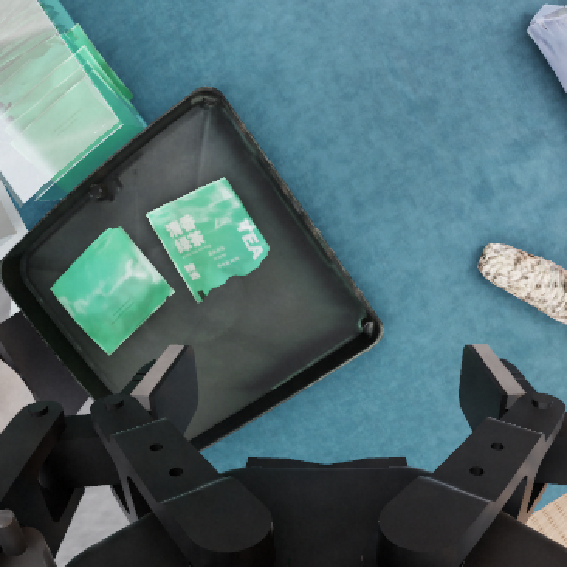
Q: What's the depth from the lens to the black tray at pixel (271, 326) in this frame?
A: 46 cm.
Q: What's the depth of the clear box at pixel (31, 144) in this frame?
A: 32 cm.
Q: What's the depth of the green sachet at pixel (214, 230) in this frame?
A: 42 cm.
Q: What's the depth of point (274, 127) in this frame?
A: 42 cm.
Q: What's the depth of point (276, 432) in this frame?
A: 49 cm.
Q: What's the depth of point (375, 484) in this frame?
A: 8 cm.
